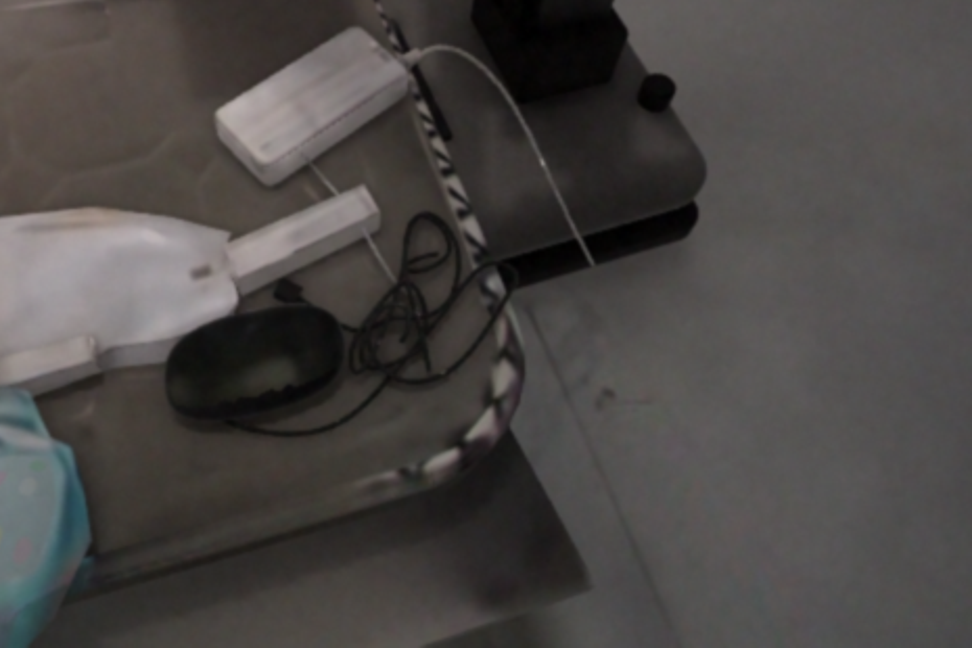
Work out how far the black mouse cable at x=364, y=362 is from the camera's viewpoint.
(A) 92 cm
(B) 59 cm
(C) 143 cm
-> B
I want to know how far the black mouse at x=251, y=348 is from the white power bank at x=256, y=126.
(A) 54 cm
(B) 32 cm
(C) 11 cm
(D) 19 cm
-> D
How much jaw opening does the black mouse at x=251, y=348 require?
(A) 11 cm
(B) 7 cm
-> B
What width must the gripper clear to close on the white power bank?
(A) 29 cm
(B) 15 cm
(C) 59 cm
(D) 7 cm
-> D
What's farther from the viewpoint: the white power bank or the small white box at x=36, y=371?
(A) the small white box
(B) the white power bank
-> B
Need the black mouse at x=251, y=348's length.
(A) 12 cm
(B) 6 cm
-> A
